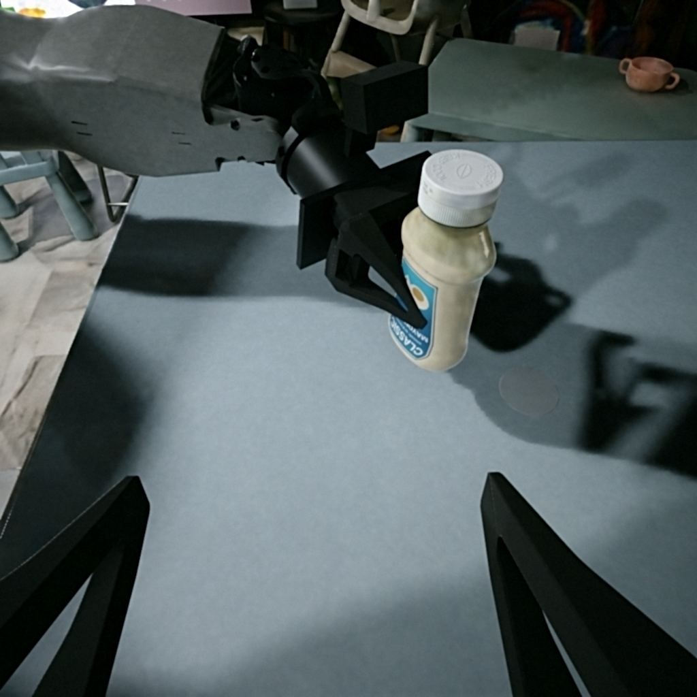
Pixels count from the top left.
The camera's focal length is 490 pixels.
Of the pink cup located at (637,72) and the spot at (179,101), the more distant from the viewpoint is the pink cup located at (637,72).
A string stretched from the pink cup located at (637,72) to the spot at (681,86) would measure 16.1 centimeters.
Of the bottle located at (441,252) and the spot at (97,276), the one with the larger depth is the spot at (97,276).
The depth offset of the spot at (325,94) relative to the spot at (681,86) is -100.3 centimeters.
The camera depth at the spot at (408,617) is 28.9 centimeters.
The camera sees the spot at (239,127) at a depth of 35.4 centimeters.
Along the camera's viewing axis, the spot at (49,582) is 9.0 centimeters out.
